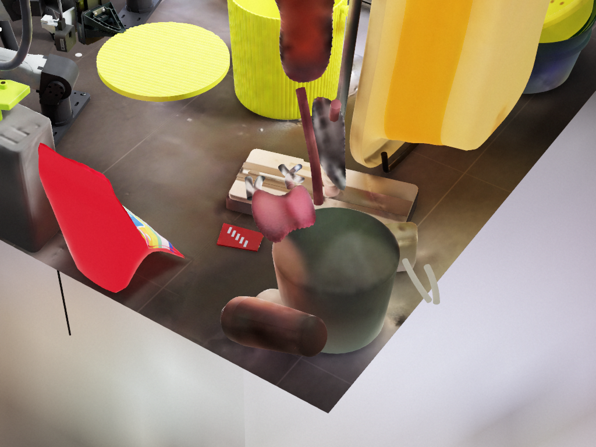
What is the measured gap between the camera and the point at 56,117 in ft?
8.56

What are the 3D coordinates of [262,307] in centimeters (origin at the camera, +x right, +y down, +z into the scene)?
(-6.0, 14.2, 209.6)

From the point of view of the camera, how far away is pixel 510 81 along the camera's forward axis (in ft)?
7.85

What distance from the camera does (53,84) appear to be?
2.54 m

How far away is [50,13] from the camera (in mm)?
2841

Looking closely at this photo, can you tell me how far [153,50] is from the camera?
2300mm

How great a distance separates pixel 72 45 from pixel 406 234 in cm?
73.3

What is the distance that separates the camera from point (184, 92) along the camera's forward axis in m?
2.20

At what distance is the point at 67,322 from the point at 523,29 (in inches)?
57.47

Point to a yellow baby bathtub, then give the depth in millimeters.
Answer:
(447, 66), 2235 millimeters

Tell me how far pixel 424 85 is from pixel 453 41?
0.384 ft

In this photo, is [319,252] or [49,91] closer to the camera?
[319,252]

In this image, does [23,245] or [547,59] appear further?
[547,59]

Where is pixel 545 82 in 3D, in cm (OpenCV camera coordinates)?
(54.8, -31.2, 273.1)

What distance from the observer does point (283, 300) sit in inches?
84.73

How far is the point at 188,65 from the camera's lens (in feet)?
7.43

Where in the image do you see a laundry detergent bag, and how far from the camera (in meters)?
(91, 235), 2.197 meters

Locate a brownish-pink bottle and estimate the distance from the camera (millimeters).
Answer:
(237,315), 2107 millimeters

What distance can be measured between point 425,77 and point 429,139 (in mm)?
163

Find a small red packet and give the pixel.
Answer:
[235, 236]

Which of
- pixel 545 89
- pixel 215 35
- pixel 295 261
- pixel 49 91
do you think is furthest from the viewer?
pixel 545 89
